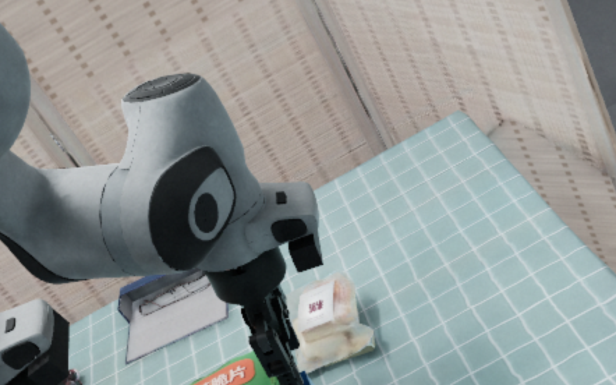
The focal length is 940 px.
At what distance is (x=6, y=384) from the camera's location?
87.3cm

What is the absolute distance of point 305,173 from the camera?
5.693ft

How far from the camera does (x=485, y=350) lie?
3.277 feet

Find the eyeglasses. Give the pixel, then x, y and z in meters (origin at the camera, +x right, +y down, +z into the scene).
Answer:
(145, 310), at (-0.233, 0.169, 1.359)

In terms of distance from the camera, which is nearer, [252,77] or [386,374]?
[386,374]

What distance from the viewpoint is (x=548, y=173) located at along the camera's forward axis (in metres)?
1.551

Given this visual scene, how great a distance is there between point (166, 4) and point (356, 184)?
455 millimetres

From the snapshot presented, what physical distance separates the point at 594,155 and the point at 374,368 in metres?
0.610

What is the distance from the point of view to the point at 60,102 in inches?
61.98

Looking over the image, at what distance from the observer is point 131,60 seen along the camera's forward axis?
1576mm

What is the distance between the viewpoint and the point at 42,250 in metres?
0.781

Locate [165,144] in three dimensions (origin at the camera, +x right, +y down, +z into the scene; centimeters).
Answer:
(-11.5, -3.9, 77.0)

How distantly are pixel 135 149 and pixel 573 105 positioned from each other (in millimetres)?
852

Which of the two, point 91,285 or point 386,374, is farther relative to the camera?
point 91,285

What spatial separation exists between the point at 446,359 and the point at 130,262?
1.340 feet

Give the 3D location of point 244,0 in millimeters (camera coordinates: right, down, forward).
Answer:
(-105, -317, 1580)

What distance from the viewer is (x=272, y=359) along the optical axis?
89.8cm

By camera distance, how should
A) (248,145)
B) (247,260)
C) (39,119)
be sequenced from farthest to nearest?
(248,145) → (39,119) → (247,260)
